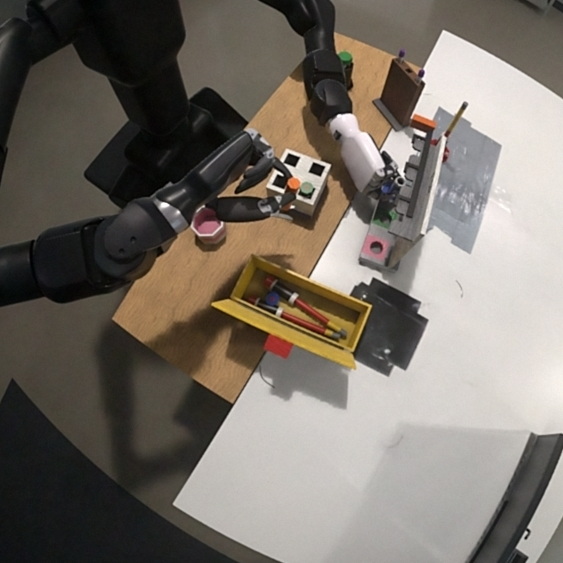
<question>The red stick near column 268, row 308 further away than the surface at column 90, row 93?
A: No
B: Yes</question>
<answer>A: No</answer>
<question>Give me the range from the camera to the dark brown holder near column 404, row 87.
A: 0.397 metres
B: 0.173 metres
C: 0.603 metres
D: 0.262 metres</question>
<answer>C: 0.603 metres</answer>
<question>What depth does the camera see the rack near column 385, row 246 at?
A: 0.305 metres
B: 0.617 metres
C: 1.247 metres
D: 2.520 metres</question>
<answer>B: 0.617 metres</answer>
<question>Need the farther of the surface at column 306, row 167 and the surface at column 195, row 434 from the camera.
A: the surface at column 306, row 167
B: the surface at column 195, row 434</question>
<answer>B: the surface at column 195, row 434</answer>
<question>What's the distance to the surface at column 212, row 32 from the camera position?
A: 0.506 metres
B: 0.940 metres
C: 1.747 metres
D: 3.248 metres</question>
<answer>C: 1.747 metres</answer>
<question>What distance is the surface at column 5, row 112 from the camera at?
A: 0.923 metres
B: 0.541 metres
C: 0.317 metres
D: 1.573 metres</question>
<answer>C: 0.317 metres</answer>
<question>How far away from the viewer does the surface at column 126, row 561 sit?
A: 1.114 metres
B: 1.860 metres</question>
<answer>A: 1.114 metres</answer>
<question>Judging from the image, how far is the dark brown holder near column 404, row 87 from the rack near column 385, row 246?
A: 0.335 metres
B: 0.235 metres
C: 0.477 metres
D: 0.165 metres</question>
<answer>A: 0.335 metres</answer>
